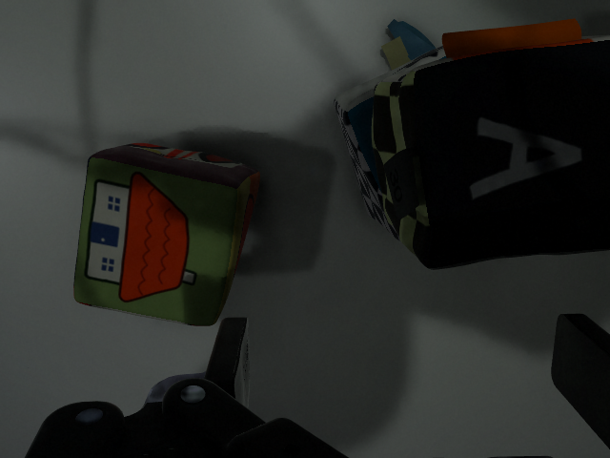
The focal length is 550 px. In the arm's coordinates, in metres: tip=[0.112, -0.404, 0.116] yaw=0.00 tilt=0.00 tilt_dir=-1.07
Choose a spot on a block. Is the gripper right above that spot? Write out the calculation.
Block: at (472, 137)
Going straight down, the gripper lands at: (340, 191)
Gap right in the image ≈ 0.031 m
Gap up in the image ≈ 0.051 m
Image right, in the arm's axes = (cos(yaw), sin(yaw)) = (cos(0.00), sin(0.00)) = (1.000, 0.000)
Image up, in the arm's axes = (-sin(yaw), cos(yaw)) = (0.000, 1.000)
Move = gap right × image right + gap up × image up = 0.031 × (1.000, 0.000) + 0.051 × (0.000, 1.000) = (0.031, 0.051) m
Target = tip + move = (0.112, -0.404) + (0.031, 0.051) = (0.143, -0.353) m
Distance to move = √(0.031² + 0.051²) = 0.060 m
Lined up (within 0.02 m)? 0.060 ≥ 0.02, so no
